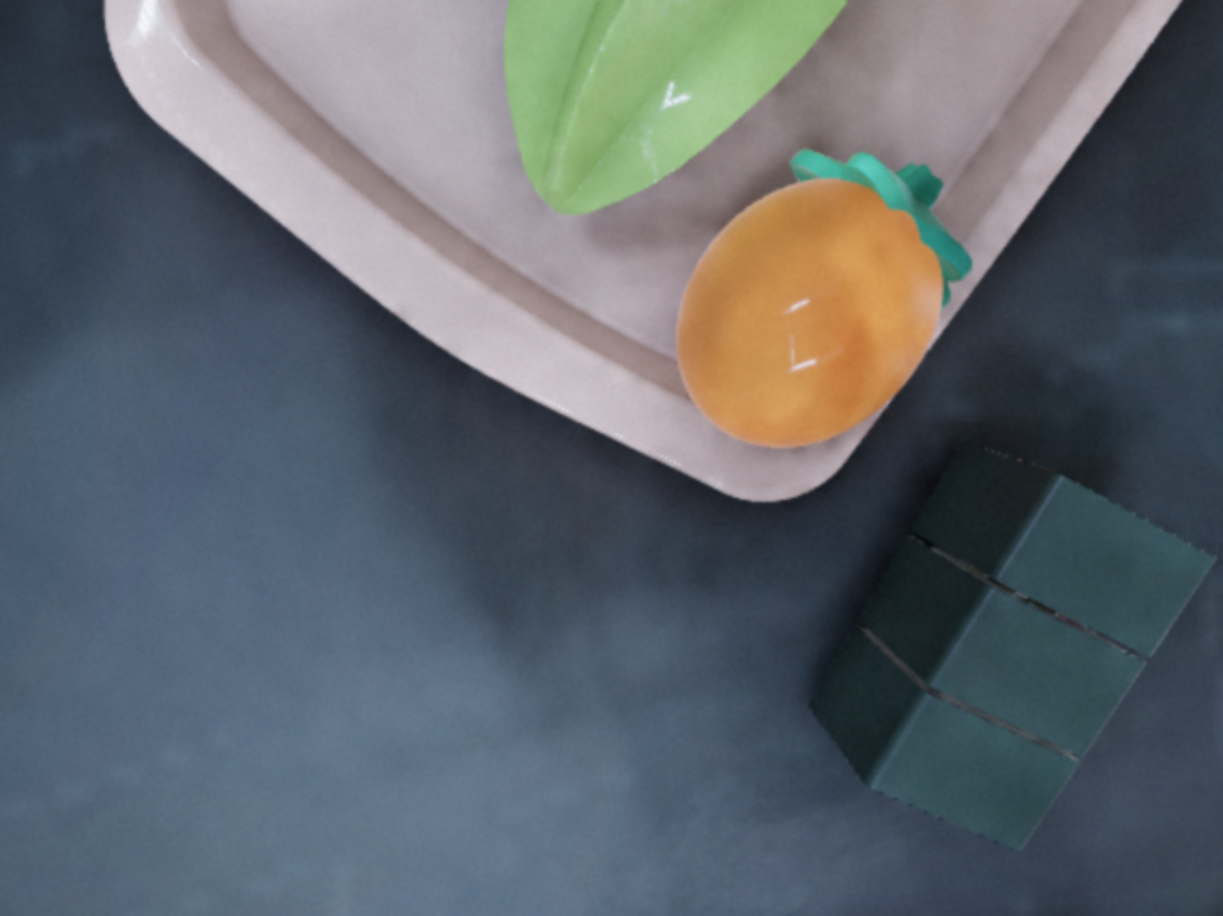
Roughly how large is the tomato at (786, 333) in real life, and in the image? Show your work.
Actual size ≈ 5.5 cm
Endpoints: (704, 416), (940, 180)
Apparent size = √((940 − 704)² + (416 − 180)²) = 334 px
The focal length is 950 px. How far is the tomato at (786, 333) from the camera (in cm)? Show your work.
Distance from the camera = focal length × actual size / apparent size = 950 × 5.5 / 334 = 15.6 cm
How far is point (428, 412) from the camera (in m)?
0.18
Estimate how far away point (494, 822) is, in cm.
21.2
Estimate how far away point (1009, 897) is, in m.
0.23
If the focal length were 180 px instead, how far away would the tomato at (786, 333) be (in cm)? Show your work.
Distance from the camera = focal length × actual size / apparent size = 180 × 5.5 / 334 = 3.0 cm
